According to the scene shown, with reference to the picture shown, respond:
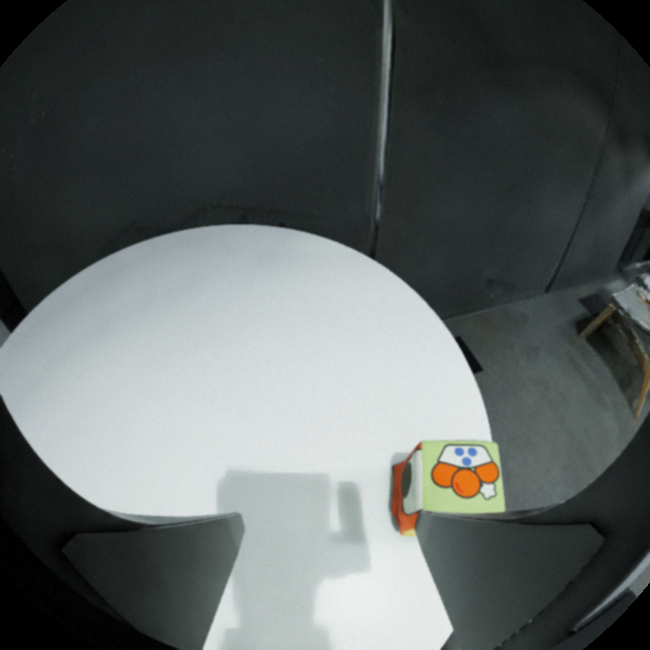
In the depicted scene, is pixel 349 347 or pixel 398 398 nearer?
pixel 398 398

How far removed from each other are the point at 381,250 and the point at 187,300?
0.758 m

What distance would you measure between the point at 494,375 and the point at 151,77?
1724mm

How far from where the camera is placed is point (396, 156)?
777mm

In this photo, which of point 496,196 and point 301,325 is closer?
point 301,325

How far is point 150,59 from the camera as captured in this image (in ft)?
1.281

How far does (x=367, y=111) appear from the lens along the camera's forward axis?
647 millimetres

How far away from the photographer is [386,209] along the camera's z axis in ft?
2.985

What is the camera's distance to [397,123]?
695 mm

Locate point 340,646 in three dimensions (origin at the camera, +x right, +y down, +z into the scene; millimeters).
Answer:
(14, 290, 139)

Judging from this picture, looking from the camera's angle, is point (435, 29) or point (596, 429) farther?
point (596, 429)

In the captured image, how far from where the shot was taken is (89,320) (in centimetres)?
43.2

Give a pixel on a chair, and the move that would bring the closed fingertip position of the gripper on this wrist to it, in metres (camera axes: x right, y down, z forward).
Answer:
(632,317), offset (1.791, -0.128, 0.872)

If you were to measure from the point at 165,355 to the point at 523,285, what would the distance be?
74.73 inches

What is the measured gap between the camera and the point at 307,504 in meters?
0.248

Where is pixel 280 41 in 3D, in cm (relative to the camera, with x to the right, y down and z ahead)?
(-11.0, -71.0, 45.7)

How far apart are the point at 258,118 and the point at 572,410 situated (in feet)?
5.909

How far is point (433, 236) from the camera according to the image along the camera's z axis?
1.045 meters
